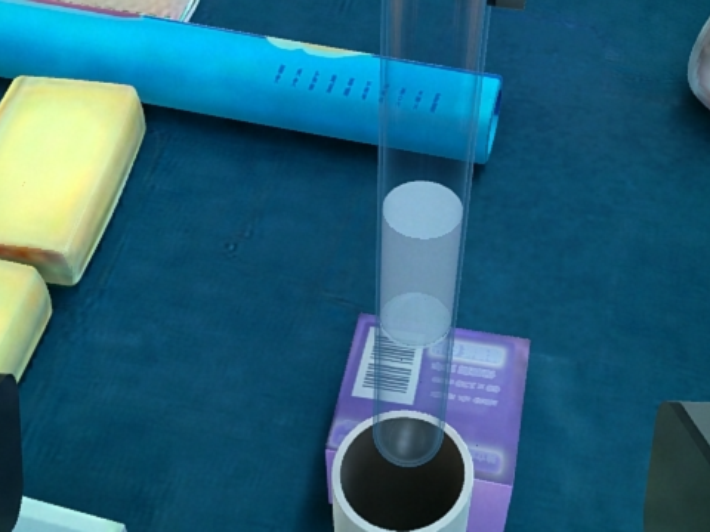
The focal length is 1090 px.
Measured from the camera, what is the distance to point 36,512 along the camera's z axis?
37.2 cm

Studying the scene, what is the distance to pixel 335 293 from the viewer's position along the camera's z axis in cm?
51.2

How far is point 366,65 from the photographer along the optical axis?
1.786ft

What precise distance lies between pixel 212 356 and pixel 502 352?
13.4cm

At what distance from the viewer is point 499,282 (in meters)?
0.515

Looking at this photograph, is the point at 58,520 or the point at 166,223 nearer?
the point at 58,520

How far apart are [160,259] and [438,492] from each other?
8.01 inches

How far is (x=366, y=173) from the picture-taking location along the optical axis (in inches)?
22.08

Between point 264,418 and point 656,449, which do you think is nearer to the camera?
point 656,449

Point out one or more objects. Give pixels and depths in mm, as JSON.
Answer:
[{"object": "yellow sponge", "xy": [77, 172], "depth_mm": 516}, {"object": "clear tube", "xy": [420, 288], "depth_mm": 253}]

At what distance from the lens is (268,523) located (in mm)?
439

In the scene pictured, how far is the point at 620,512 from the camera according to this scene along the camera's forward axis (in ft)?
1.444

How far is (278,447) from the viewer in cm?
46.1

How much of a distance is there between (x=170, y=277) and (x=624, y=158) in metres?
0.239

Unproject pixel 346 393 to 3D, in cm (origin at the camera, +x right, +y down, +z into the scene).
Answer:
(-0.3, 5.0, 42.5)

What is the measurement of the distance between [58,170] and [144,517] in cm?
17.3

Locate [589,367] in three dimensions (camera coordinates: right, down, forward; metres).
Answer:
(0.104, 0.045, 0.484)

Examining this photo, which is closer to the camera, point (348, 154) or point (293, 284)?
point (293, 284)
